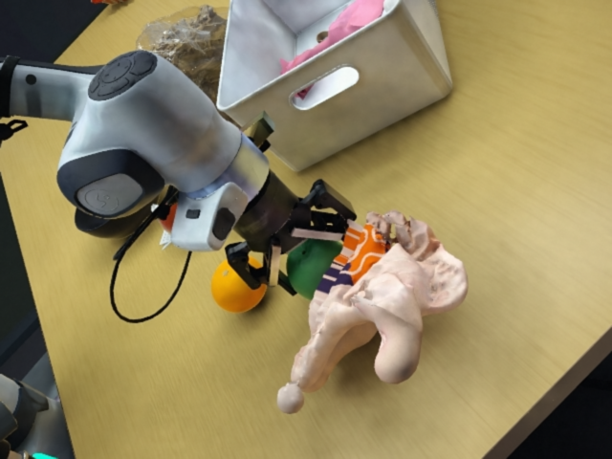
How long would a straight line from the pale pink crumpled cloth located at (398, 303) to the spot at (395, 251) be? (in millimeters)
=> 89
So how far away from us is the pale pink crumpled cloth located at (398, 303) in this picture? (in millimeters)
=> 636
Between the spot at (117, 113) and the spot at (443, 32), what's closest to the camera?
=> spot at (117, 113)
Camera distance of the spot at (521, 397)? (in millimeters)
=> 663
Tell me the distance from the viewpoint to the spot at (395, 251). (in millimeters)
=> 714
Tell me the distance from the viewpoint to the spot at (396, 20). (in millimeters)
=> 863
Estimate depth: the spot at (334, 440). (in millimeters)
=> 761
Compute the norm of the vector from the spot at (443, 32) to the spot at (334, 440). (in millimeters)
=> 605
